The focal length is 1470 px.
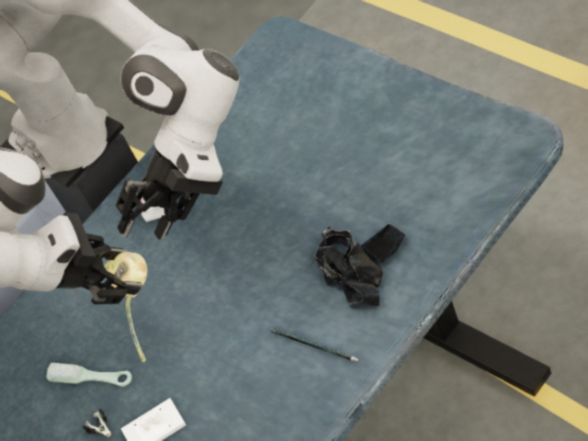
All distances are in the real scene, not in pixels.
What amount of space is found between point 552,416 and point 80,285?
1.24 meters

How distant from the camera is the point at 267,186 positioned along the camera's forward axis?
2749 mm

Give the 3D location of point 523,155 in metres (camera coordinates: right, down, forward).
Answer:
(0.412, -0.116, 2.633)

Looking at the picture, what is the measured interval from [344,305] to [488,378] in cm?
82.0

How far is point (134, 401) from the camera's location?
2.55 m

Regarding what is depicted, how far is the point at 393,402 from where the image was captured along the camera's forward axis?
329.0cm

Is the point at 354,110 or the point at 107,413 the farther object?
the point at 354,110

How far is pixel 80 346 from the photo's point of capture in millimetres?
2647

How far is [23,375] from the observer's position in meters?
2.64

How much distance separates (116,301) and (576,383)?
1217mm

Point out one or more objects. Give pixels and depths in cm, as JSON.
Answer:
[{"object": "black strap", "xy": [364, 281], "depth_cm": 253.5}, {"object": "white rectangular plate", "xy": [166, 415], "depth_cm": 249.9}, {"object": "dark green pencil", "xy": [313, 345], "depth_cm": 250.7}]

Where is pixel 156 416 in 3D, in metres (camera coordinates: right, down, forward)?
(-0.232, 0.332, 2.480)

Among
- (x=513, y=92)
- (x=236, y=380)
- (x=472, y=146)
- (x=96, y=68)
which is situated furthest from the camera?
(x=96, y=68)

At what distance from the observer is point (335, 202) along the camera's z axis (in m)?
2.69

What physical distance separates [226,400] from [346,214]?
1.360 feet

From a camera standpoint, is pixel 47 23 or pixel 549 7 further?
pixel 549 7

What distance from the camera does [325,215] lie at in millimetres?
2673

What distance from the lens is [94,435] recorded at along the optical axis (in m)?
2.53
